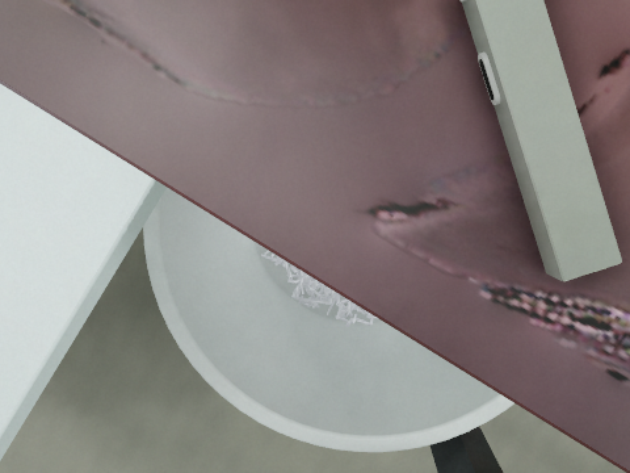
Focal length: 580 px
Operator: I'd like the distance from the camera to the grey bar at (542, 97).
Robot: 5.3 in
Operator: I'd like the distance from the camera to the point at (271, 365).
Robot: 25.7 in
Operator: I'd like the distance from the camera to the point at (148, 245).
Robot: 21.8 in
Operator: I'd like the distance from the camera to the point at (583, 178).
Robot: 5.3 in
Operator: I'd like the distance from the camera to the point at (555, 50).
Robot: 5.2 in
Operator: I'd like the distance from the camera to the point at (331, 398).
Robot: 24.9 in
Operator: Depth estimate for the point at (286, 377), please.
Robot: 25.4 in
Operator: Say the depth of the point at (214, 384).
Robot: 22.1 in
